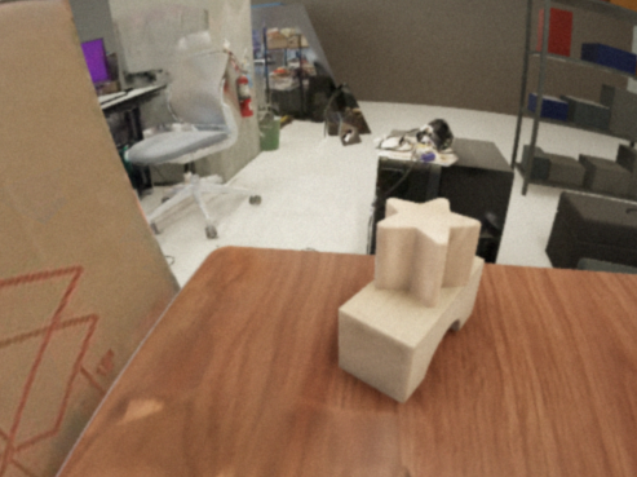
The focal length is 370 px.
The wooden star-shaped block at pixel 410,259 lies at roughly 4.7 inches from the camera.
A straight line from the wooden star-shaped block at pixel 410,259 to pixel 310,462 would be 2.8 inches long.
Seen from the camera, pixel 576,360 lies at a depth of 4.8 inches.
